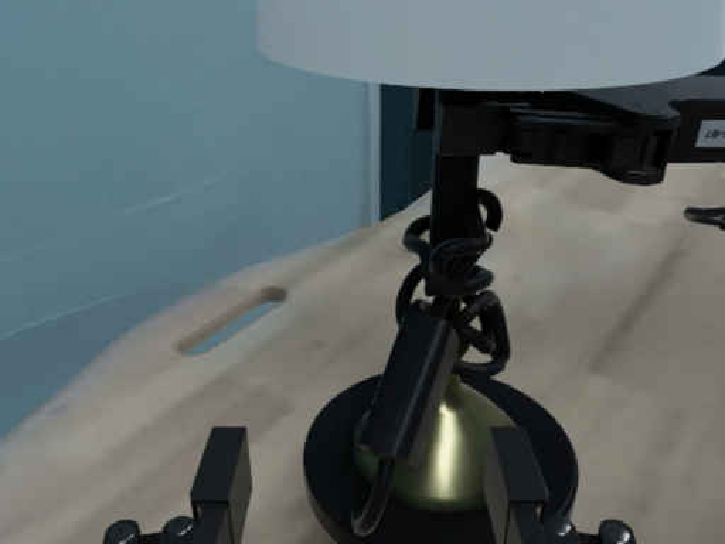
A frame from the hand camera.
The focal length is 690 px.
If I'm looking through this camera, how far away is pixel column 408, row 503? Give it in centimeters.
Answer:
I'd estimate 30.2 centimeters.
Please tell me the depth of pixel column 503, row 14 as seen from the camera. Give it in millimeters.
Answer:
The depth is 170 millimeters.
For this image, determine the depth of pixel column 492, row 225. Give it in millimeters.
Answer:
Depth: 279 millimeters.
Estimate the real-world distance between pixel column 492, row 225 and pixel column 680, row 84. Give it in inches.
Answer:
The distance is about 3.7 inches.
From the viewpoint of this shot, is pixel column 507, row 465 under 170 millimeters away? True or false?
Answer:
true
